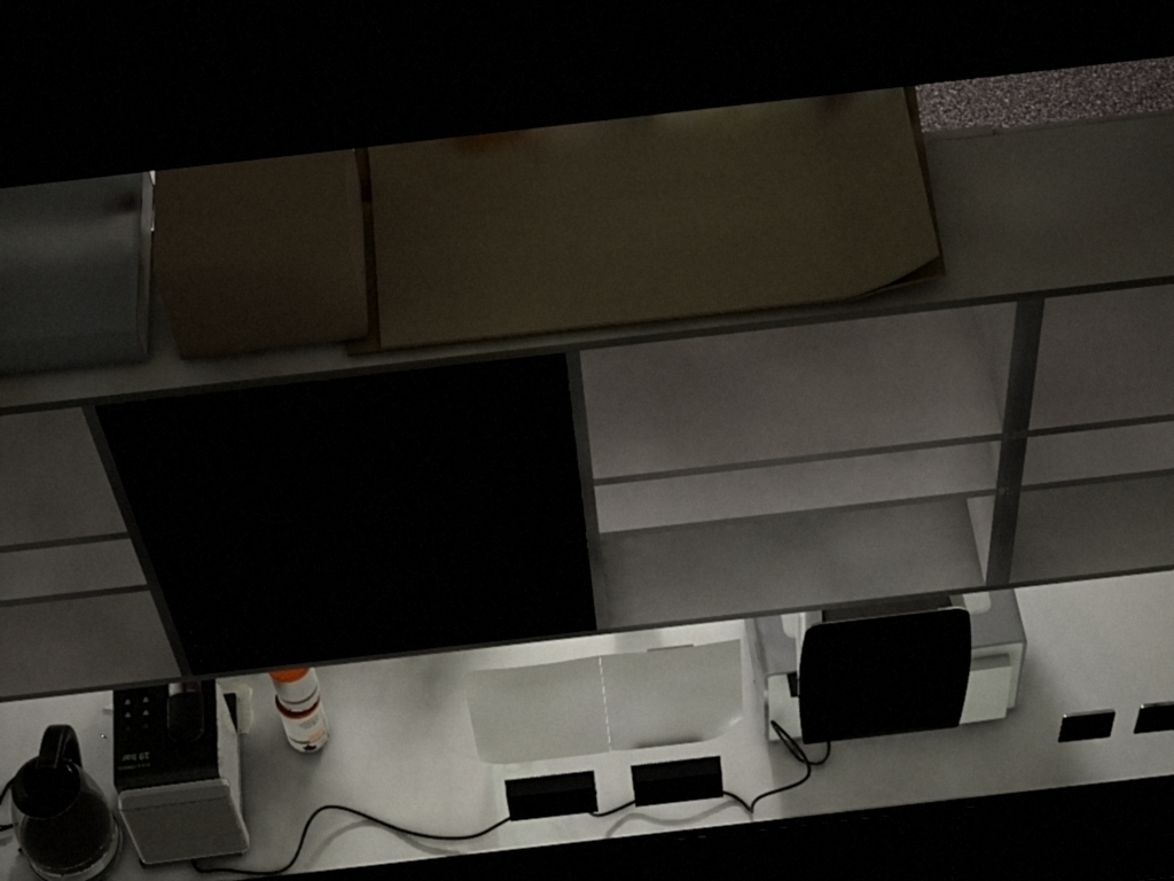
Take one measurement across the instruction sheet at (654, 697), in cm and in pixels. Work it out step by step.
Physical size ~ 21.2 cm
Opposite edges: (605, 703), (741, 687)
Size in pixels = sqrt((741 - 605)**2 + (703 - 687)**2) = 137 px
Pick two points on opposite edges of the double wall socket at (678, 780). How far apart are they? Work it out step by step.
Physical size ~ 14.4 cm
Opposite edges: (633, 786), (722, 776)
Size in pixels = sqrt((722 - 633)**2 + (786 - 776)**2) = 90 px
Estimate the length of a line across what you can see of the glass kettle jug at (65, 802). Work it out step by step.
Physical size ~ 15.2 cm
Opposite edges: (13, 827), (99, 787)
Size in pixels = sqrt((99 - 13)**2 + (827 - 787)**2) = 95 px
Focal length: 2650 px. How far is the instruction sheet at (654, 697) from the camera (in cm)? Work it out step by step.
Distance from the camera = focal length * physical size / size in pixels = 2650 * 21.2 / 137 = 410.1 cm
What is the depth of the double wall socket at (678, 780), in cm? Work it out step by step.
Distance from the camera = focal length * physical size / size in pixels = 2650 * 14.4 / 90 = 424.0 cm
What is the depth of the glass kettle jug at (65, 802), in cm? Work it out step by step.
Distance from the camera = focal length * physical size / size in pixels = 2650 * 15.2 / 95 = 424.0 cm
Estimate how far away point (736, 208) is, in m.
3.422
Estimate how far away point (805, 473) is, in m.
3.725
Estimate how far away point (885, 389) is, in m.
3.635
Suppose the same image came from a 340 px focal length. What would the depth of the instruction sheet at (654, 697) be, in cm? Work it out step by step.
Distance from the camera = focal length * physical size / size in pixels = 340 * 21.2 / 137 = 52.6 cm
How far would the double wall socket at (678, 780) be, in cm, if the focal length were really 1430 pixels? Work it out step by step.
Distance from the camera = focal length * physical size / size in pixels = 1430 * 14.4 / 90 = 228.8 cm
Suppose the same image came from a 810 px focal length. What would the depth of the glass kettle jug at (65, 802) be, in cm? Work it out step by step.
Distance from the camera = focal length * physical size / size in pixels = 810 * 15.2 / 95 = 129.6 cm
